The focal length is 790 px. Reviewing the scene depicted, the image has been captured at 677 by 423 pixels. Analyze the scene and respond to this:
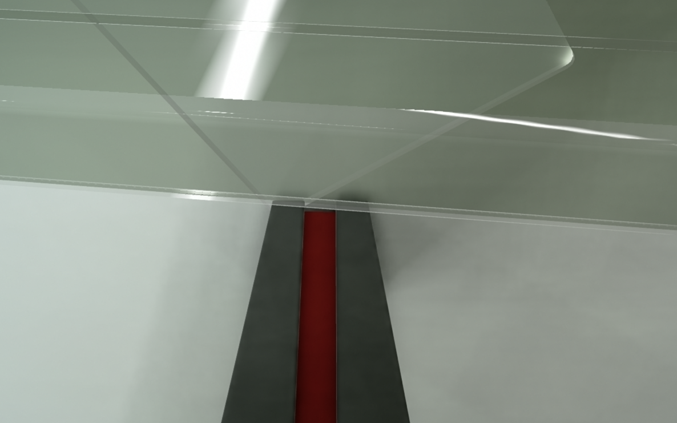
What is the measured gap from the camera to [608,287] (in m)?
0.130

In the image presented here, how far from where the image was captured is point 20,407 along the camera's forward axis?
14.9 centimetres

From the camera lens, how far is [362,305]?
0.099m

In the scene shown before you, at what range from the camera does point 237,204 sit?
119 millimetres

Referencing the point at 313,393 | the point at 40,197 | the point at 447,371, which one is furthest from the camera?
the point at 447,371

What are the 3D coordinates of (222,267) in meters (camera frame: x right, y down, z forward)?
(-0.019, 0.009, 0.127)

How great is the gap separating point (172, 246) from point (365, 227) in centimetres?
3.3

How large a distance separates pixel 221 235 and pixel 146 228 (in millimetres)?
12

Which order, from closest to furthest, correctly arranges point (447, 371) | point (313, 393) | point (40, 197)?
point (313, 393) → point (40, 197) → point (447, 371)

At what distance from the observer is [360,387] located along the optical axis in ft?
0.291

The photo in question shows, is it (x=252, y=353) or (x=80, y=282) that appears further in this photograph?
(x=80, y=282)

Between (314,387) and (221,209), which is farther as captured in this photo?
(221,209)

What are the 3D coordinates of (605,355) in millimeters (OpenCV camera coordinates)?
(47, 26, 140)

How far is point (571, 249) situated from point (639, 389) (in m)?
0.039

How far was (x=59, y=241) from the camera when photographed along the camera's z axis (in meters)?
0.124

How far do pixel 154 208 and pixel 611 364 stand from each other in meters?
0.084

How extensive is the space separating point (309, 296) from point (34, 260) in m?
0.052

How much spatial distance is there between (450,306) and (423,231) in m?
0.017

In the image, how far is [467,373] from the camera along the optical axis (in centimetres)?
14.3

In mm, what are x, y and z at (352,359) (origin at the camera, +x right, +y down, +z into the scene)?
(2, 17, 92)

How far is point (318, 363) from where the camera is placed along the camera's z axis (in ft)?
0.303

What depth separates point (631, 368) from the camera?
14.2 cm

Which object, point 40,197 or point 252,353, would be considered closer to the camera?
point 252,353
